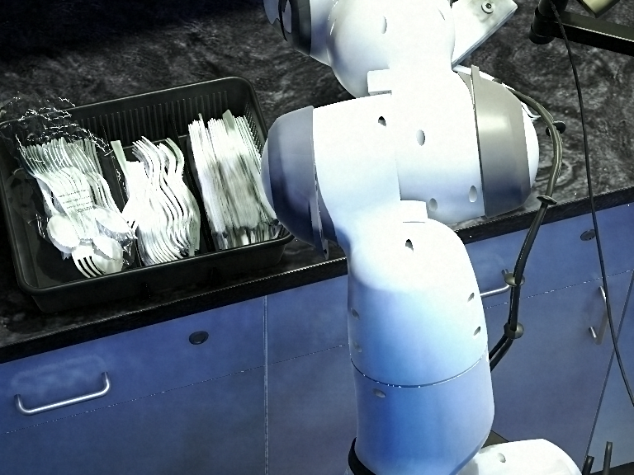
> Measure how far the white forks at (150, 245) and the knife at (256, 175) are from each other.
~0.15 m
> How far apart are the white plastic utensils at (54, 150) and the spot at (580, 48) in real space, point to point?
~0.66 m
> Based on this photo, what's the distance between the spot at (188, 375) and the spot at (351, 463)?
~0.74 m
